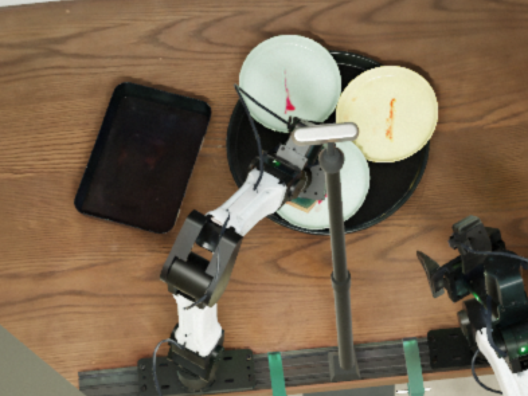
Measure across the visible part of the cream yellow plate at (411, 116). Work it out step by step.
Actual span ≈ 17.8 cm
Opposite edges: (358, 76), (420, 148)
Span in the image = √((420 − 358)² + (148 − 76)²) = 95 px
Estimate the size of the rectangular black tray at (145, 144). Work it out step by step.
Actual span ≈ 26.4 cm
Opposite edges: (119, 226), (166, 91)
Span in the image = √((166 − 119)² + (226 − 91)²) = 143 px
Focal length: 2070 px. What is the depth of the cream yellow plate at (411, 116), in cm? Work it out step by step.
Depth = focal length × actual span ÷ span in the image = 2070 × 17.8 ÷ 95 = 387.9 cm
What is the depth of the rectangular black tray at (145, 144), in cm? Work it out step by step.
Depth = focal length × actual span ÷ span in the image = 2070 × 26.4 ÷ 143 = 382.2 cm
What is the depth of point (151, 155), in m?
3.73
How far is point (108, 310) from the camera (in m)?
3.62
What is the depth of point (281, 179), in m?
3.33
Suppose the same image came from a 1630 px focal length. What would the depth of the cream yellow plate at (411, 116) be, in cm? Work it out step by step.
Depth = focal length × actual span ÷ span in the image = 1630 × 17.8 ÷ 95 = 305.4 cm
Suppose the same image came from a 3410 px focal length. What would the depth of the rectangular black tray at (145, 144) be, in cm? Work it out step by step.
Depth = focal length × actual span ÷ span in the image = 3410 × 26.4 ÷ 143 = 629.5 cm
